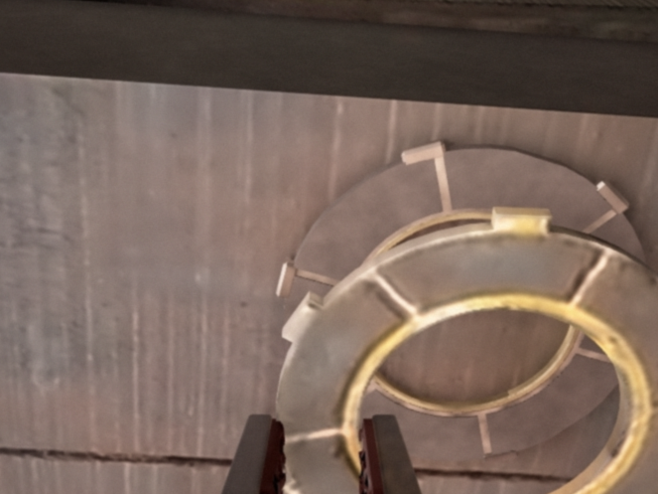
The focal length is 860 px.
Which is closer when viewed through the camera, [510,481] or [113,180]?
[113,180]

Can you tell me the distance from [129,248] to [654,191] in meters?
0.13

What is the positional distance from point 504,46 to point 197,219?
115 millimetres

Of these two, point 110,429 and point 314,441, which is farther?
point 110,429

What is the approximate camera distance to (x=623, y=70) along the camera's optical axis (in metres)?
0.25

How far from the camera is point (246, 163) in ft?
0.69

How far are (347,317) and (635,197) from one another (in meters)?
0.09

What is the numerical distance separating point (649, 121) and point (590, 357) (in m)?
0.07

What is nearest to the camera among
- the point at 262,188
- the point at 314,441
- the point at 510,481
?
the point at 314,441

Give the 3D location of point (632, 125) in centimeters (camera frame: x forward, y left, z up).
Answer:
(20.8, -7.3, 2.9)

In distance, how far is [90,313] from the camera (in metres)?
0.23

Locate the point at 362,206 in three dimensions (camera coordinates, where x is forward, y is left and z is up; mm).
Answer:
(214, -8, 10)

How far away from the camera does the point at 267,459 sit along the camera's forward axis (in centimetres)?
16.9

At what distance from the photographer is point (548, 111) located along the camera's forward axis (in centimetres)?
20.6

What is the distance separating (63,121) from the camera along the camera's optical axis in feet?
0.68

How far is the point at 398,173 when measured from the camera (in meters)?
0.21

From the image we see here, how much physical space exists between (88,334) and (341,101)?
0.10 metres

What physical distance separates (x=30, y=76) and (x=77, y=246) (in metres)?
0.04

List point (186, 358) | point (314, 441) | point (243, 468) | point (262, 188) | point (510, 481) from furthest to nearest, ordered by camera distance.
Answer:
point (510, 481) → point (186, 358) → point (262, 188) → point (314, 441) → point (243, 468)

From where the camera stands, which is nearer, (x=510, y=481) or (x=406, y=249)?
(x=406, y=249)

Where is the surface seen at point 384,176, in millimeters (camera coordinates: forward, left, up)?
(210, -14, 17)

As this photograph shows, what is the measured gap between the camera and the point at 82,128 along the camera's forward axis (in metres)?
0.21

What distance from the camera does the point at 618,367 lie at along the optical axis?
18.5cm
